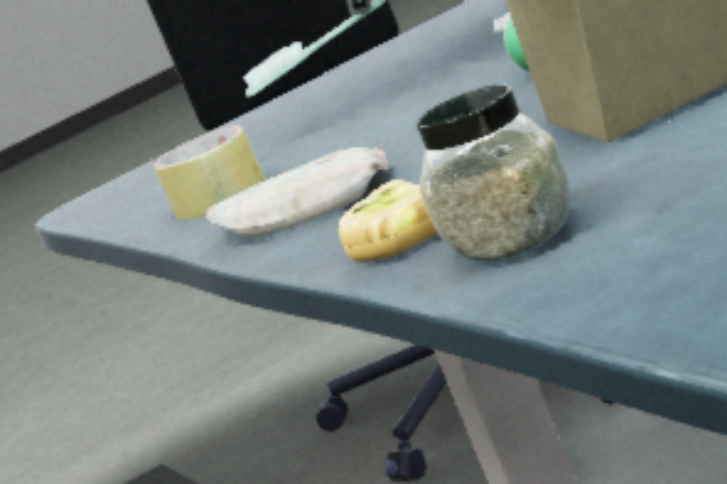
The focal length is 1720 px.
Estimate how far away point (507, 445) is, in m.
1.878
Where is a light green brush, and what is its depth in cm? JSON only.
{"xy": [286, 57], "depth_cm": 167.1}
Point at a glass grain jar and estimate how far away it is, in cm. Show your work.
Location: (524, 200)
Edges: (430, 219), (564, 166)
Size in the image = √((564 − 430)² + (219 − 166)²) = 144 px
Physical size ≈ 9.2 cm
Distance from the camera = focal length × physical size / size in the image = 1720 × 9.2 / 144 = 109.9 cm
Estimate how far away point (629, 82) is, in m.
1.250
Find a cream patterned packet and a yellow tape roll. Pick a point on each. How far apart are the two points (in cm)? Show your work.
Cream patterned packet: pixel (305, 183), depth ≈ 139.0 cm
Yellow tape roll: pixel (202, 185), depth ≈ 154.9 cm
Difference in the image plane ≈ 9.1 cm
Depth difference = 154.9 − 139.0 = 15.9 cm
Total distance = √(difference in the image plane² + depth difference²) = √(9.1² + 15.9²) = 18.3 cm
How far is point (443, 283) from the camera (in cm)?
111.6
